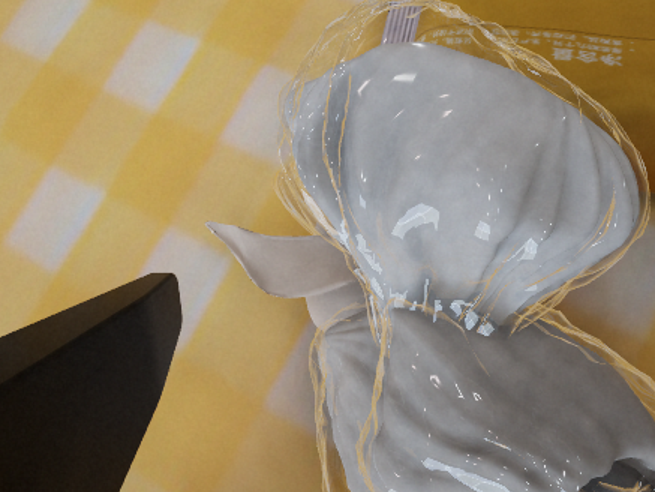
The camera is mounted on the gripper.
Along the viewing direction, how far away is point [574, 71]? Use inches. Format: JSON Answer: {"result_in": 5.9}
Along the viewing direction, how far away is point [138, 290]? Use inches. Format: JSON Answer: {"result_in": 3.9}
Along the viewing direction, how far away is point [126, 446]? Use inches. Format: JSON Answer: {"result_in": 3.7}
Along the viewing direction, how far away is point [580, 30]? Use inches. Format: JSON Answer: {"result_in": 6.1}
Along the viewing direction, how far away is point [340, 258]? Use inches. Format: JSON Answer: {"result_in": 5.3}
